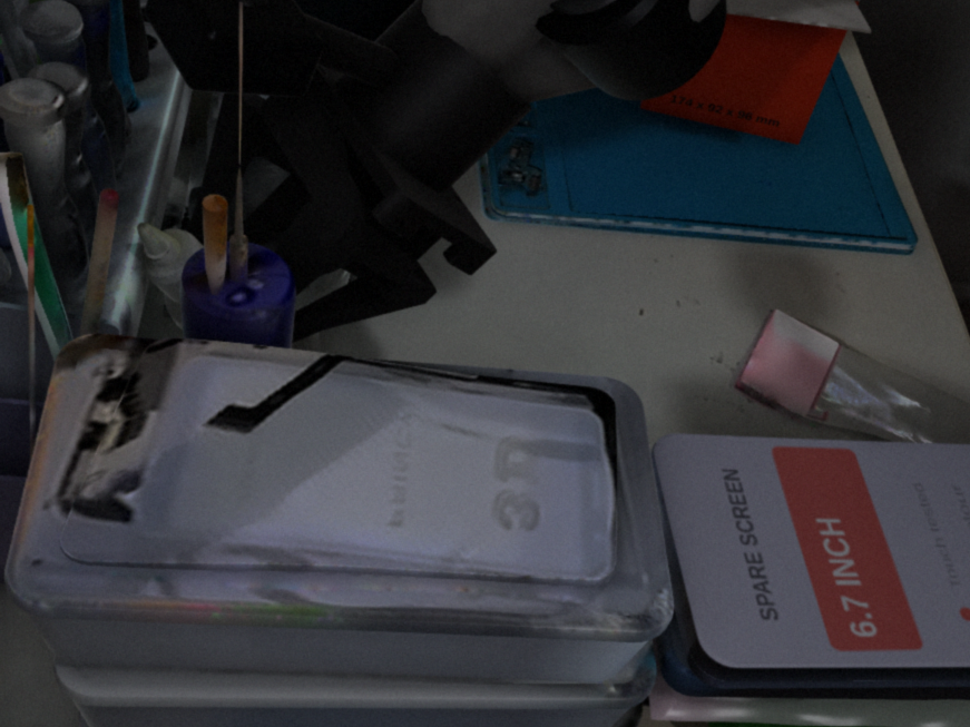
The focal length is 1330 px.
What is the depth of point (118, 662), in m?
0.38
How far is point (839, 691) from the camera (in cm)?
43.3
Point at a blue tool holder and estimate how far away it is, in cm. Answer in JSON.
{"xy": [248, 277], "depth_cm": 43.2}
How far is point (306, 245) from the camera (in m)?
0.46
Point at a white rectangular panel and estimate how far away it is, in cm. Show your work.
Pixel: (413, 487)
Opposite edges: (96, 450), (616, 471)
Span in the image = √((616 − 96)² + (471 − 450)²) = 520 px
Real span ≈ 15.5 cm
Depth = focal length × real span / span in the image = 1330 × 15.5 / 520 = 39.6 cm
